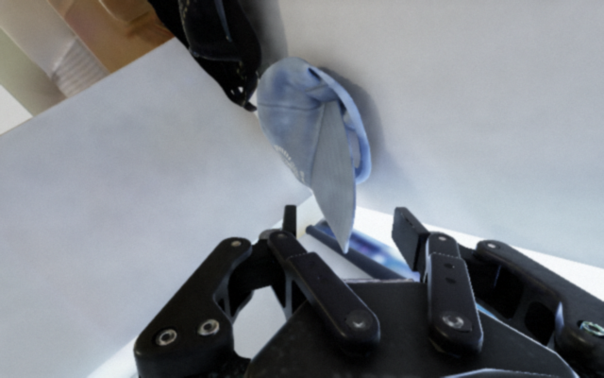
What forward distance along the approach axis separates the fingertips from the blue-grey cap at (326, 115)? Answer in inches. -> 4.2 inches
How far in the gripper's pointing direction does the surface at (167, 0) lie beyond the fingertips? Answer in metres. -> 0.260 metres
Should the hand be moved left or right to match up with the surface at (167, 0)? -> left
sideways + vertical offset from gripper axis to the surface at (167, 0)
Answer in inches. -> left by 7.8 inches and up by 7.6 inches
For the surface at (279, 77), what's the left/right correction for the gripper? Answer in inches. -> left by 1.8 inches
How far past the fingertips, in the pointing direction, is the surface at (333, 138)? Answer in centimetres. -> 8.8 centimetres
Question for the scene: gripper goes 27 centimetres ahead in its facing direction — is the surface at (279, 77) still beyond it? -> no
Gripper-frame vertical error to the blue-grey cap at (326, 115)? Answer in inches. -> up by 2.2 inches
